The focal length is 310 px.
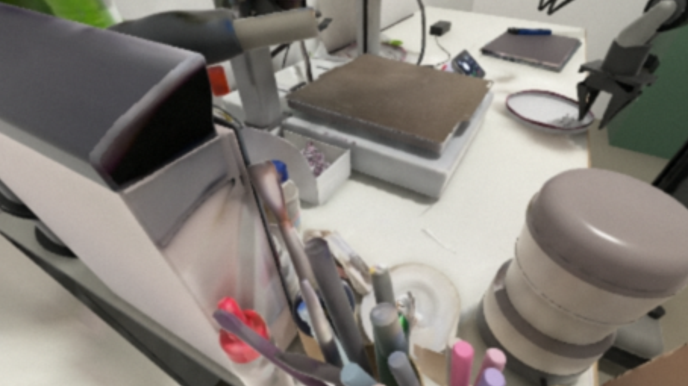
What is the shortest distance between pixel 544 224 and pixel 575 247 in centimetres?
2.3

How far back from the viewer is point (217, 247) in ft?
0.562

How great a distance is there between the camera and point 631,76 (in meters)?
0.455

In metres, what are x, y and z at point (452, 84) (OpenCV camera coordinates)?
(0.200, -0.192, 0.534)

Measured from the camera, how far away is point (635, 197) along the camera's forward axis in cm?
17.6

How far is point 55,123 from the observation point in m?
0.126

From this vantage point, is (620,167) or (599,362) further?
(620,167)

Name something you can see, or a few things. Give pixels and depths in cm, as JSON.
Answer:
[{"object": "dark grey marker", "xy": [353, 345], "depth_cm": 17.9}, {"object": "cylindrical container", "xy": [529, 329], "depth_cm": 22.1}, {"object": "white round dish", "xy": [534, 115], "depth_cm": 60.4}]

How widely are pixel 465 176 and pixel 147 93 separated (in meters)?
0.434

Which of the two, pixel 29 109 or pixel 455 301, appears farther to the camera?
pixel 455 301

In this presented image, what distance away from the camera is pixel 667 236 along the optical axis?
5.93 inches

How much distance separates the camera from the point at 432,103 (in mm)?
475

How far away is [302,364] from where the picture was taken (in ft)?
0.426

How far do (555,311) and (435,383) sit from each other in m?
0.120

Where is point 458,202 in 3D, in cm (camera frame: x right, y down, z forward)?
(16.9, 1.5, 42.2)

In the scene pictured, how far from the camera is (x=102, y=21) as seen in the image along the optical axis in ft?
1.020

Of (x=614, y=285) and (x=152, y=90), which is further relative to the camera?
(x=614, y=285)

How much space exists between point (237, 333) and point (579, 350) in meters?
0.241
